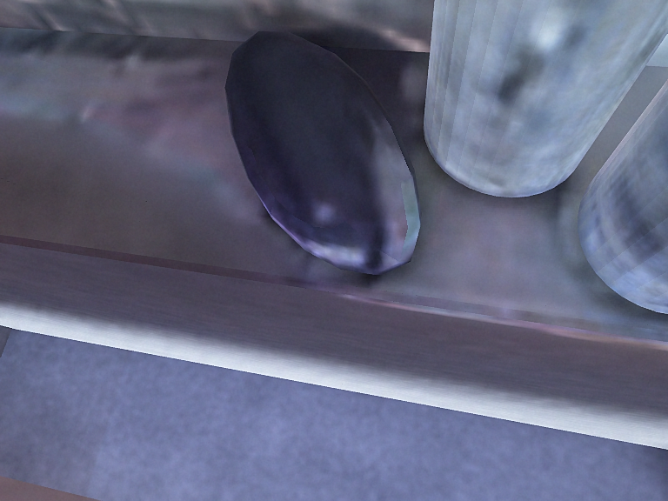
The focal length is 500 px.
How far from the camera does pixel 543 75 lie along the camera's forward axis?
124 millimetres

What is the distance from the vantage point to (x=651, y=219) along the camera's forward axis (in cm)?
13.4

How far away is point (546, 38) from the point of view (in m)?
0.114

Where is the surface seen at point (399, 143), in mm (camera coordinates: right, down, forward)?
(24, -39, 185)

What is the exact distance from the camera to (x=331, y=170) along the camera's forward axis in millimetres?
174

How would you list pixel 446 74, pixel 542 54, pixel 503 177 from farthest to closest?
pixel 503 177
pixel 446 74
pixel 542 54

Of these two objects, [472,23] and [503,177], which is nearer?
[472,23]

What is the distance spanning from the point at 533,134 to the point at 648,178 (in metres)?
0.033

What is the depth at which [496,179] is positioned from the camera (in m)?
0.176

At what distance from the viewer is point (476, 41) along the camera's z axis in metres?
0.128

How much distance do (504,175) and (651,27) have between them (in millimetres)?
66

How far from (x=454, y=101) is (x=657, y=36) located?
0.054 metres

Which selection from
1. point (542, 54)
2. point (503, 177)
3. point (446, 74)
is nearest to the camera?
point (542, 54)

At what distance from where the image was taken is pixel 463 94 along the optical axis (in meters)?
0.148

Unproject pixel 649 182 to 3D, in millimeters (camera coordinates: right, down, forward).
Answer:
(82, -18, 131)

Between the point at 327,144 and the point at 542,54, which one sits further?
the point at 327,144

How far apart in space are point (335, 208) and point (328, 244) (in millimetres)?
15

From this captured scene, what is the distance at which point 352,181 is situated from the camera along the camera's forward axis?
17.4cm

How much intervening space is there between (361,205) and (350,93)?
0.134 ft

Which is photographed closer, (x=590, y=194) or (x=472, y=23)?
(x=472, y=23)

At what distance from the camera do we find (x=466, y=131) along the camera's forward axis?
0.161m

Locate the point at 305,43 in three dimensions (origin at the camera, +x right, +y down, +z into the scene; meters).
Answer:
(-0.010, -0.076, 0.185)
